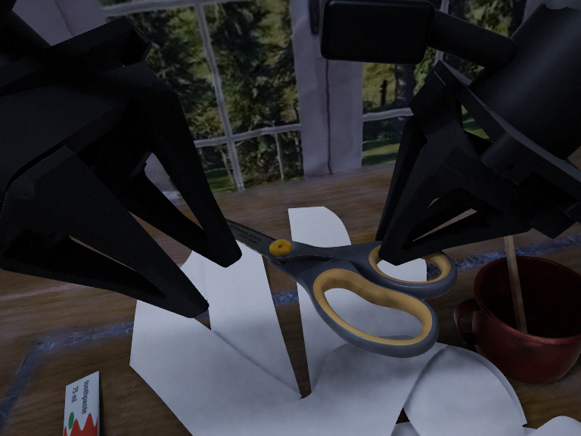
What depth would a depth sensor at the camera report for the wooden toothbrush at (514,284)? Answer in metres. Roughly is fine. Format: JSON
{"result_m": 0.36}

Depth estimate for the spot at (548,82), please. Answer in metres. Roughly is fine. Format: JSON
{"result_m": 0.16}

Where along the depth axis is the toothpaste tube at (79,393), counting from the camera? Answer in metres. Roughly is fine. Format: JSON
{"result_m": 0.42}

